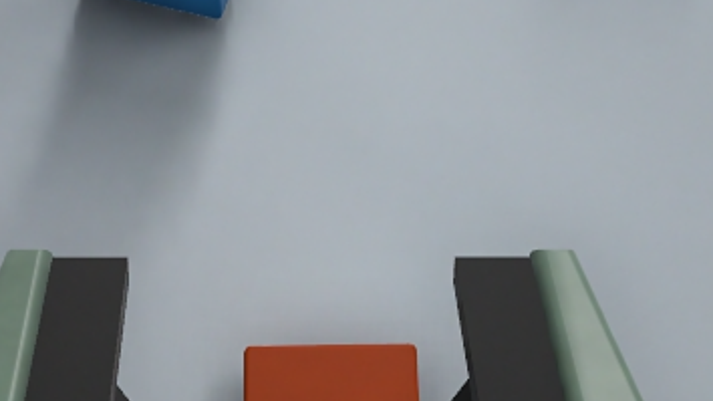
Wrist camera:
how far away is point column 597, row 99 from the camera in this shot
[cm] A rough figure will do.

Approximately 25 cm.

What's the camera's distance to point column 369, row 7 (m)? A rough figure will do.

Approximately 0.25 m.

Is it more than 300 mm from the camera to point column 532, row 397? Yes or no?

No.

